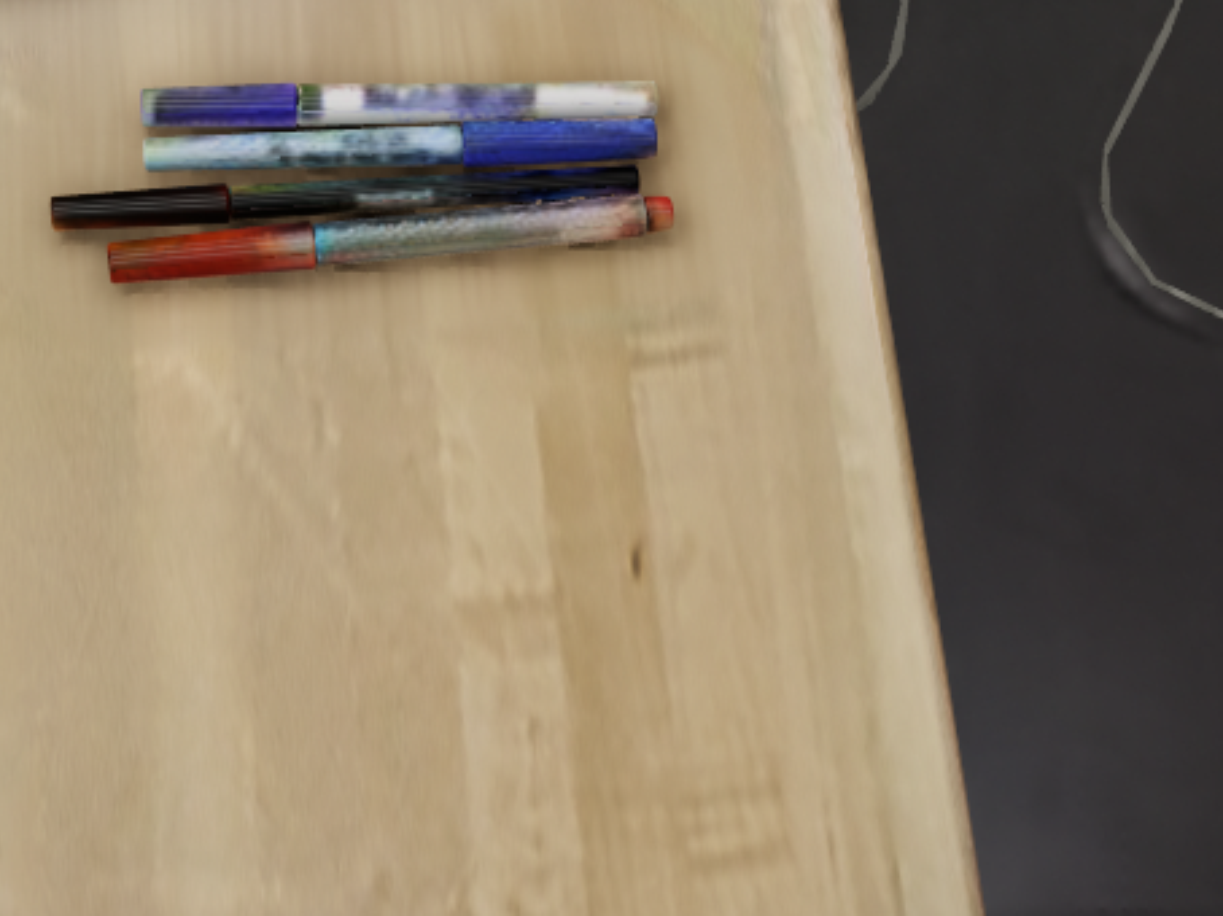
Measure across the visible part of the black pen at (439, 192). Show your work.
Physical size ≈ 11.2 cm
Opposite edges: (229, 203), (640, 182)
Size in pixels = √((640 − 229)² + (203 − 182)²) = 412 px
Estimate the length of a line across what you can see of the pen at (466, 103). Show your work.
Physical size ≈ 14.2 cm
Opposite edges: (140, 106), (657, 102)
Size in pixels = √((657 − 140)² + (106 − 102)²) = 517 px
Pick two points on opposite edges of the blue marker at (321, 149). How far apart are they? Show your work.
Physical size ≈ 8.7 cm
Opposite edges: (143, 157), (462, 144)
Size in pixels = √((462 − 143)² + (157 − 144)²) = 319 px
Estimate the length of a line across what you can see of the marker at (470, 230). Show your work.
Physical size ≈ 9.8 cm
Opposite edges: (315, 245), (672, 212)
Size in pixels = √((672 − 315)² + (245 − 212)²) = 359 px
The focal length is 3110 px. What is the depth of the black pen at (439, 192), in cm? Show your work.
Depth = focal length × physical size / size in pixels = 3110 × 11.2 / 412 = 84.5 cm
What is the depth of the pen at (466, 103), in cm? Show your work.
Depth = focal length × physical size / size in pixels = 3110 × 14.2 / 517 = 85.4 cm
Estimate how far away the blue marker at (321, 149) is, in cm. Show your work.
Depth = focal length × physical size / size in pixels = 3110 × 8.7 / 319 = 84.8 cm
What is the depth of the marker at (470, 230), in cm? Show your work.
Depth = focal length × physical size / size in pixels = 3110 × 9.8 / 359 = 84.9 cm
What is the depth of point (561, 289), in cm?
84.3
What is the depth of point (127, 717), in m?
0.78
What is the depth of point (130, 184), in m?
0.85
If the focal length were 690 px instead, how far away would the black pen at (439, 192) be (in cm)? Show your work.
Depth = focal length × physical size / size in pixels = 690 × 11.2 / 412 = 18.8 cm
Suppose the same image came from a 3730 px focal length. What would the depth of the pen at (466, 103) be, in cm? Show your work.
Depth = focal length × physical size / size in pixels = 3730 × 14.2 / 517 = 102.4 cm
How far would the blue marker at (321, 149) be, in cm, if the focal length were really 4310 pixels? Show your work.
Depth = focal length × physical size / size in pixels = 4310 × 8.7 / 319 = 117.5 cm
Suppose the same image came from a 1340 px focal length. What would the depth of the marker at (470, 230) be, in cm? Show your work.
Depth = focal length × physical size / size in pixels = 1340 × 9.8 / 359 = 36.6 cm
